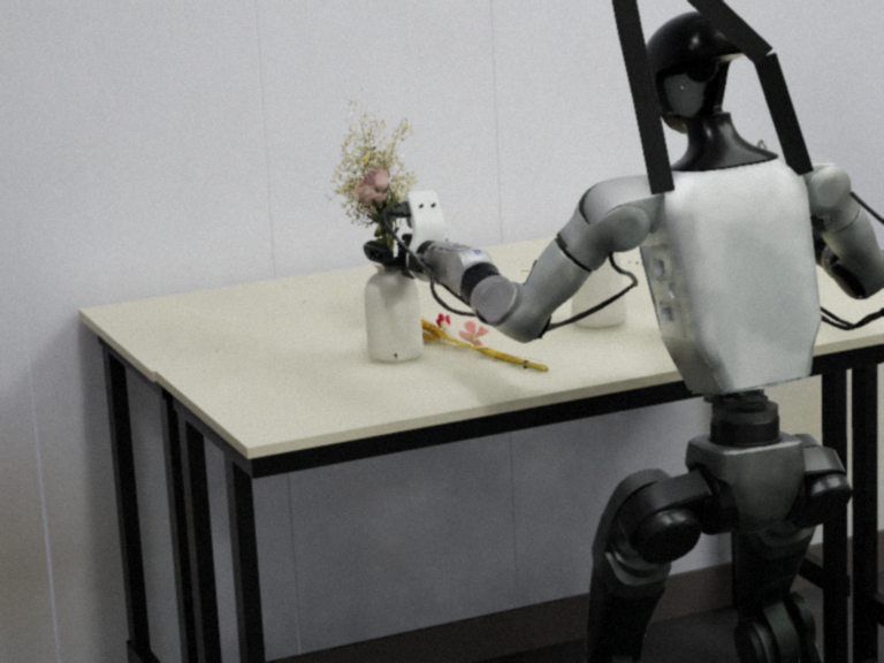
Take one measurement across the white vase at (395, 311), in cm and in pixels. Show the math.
Real size: about 7.8 cm
Opposite edges: (364, 314), (420, 310)
Size in pixels = sqrt((420 - 364)^2 + (314 - 310)^2) = 56 px
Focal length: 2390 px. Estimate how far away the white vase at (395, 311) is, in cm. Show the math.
Distance from the camera = focal length * real size / size in pixels = 2390 * 7.8 / 56 = 332.9 cm
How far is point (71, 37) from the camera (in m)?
3.650
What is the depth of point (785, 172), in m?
3.019
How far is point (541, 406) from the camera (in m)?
3.233
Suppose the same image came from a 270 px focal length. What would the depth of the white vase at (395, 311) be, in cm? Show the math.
Distance from the camera = focal length * real size / size in pixels = 270 * 7.8 / 56 = 37.6 cm
